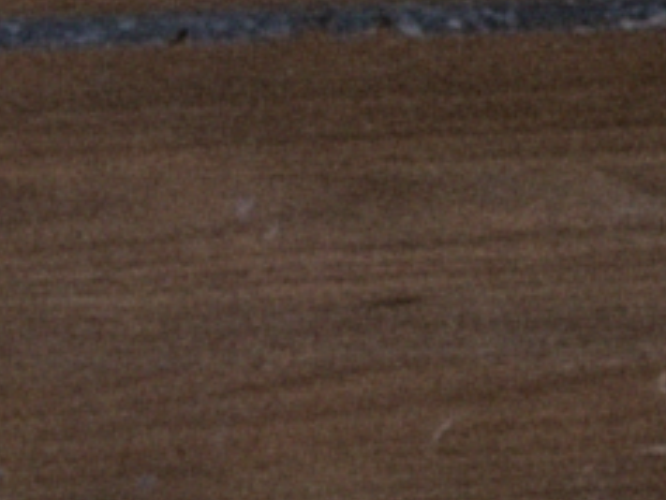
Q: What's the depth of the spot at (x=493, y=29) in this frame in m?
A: 0.433
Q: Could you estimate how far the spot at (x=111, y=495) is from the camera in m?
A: 0.278
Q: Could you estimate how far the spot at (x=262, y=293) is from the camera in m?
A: 0.334
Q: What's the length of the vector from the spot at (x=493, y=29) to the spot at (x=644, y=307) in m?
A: 0.134
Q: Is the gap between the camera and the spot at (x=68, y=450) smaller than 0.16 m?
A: No
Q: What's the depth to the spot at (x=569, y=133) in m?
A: 0.404
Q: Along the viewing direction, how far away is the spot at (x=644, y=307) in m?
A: 0.361
